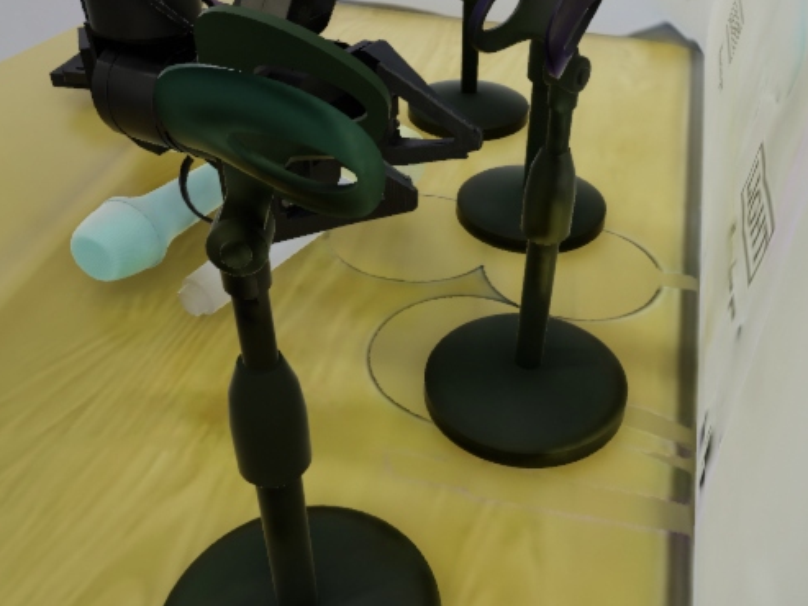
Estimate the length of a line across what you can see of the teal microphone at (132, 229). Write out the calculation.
True span ≈ 4.9 cm
Edges: (116, 196), (151, 266)
Apparent span = √((151 − 116)² + (266 − 196)²) = 78 px
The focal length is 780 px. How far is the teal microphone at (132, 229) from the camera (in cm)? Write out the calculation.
Depth = focal length × true span / apparent span = 780 × 4.9 / 78 = 49.0 cm
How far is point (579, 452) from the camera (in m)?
0.41
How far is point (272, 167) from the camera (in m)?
0.18
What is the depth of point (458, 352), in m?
0.45
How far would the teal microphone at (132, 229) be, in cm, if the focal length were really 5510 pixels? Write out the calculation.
Depth = focal length × true span / apparent span = 5510 × 4.9 / 78 = 346.1 cm
